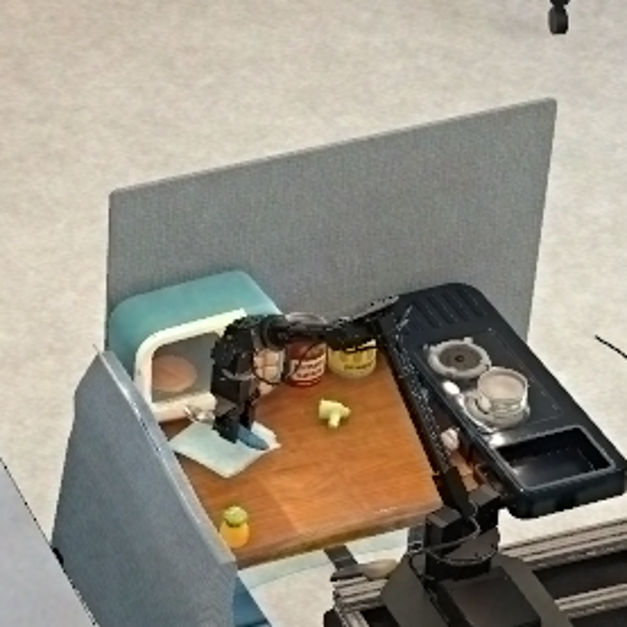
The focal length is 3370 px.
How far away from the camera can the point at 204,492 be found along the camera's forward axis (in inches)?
174.58

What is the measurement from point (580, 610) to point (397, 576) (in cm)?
23.7

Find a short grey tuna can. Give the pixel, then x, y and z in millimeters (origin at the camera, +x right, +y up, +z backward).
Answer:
(501, 388), at (253, -101, -4541)

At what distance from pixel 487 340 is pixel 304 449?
33.2 cm

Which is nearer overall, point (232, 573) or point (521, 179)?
point (232, 573)

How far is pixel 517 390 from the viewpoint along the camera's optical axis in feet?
14.89

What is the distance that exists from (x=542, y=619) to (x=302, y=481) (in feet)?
1.44

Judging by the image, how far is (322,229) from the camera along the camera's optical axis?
463.3 centimetres

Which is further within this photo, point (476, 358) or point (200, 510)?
point (476, 358)

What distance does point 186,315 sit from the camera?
4.49m

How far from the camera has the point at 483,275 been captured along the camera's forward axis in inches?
189.79

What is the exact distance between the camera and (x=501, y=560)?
4.28 metres

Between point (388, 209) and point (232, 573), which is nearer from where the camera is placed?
point (232, 573)

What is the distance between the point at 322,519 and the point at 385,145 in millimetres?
541

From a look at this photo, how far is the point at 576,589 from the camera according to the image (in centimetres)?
433.5

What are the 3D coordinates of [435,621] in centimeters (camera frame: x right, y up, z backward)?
(15.2, -38.2, -417.6)

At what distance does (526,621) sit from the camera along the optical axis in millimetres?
4119

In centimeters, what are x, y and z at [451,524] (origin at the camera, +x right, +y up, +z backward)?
(17.0, -25.9, -414.2)
